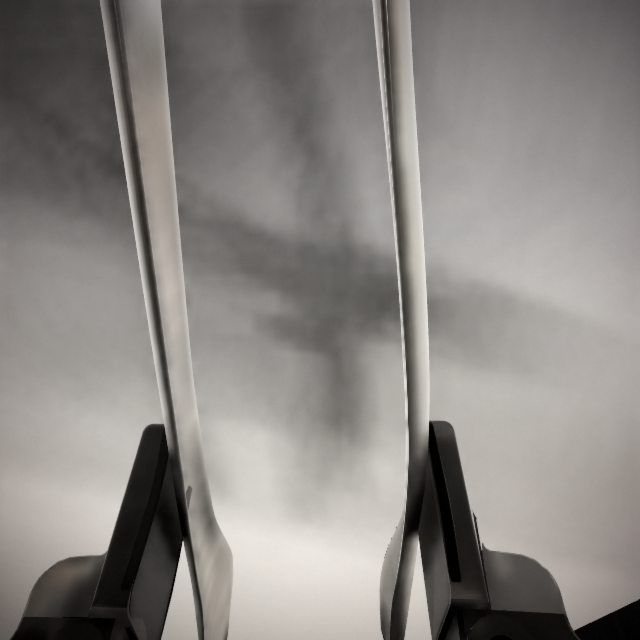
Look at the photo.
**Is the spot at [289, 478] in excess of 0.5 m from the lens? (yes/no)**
No.

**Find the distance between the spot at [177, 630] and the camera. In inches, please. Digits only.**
13.5

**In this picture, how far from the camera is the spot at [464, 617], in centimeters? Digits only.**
9.3

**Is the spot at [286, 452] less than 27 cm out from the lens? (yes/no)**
Yes.

